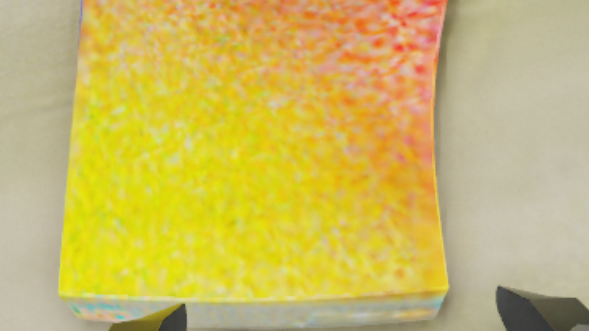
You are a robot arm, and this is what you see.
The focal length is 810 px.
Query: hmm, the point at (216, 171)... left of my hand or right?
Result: Left
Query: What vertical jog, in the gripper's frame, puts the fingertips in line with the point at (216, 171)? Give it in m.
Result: Up 0.028 m
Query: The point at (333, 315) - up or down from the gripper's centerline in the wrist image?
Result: Down
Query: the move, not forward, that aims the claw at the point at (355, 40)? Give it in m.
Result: Right 0.010 m, then up 0.072 m
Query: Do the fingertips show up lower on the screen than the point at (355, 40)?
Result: Yes
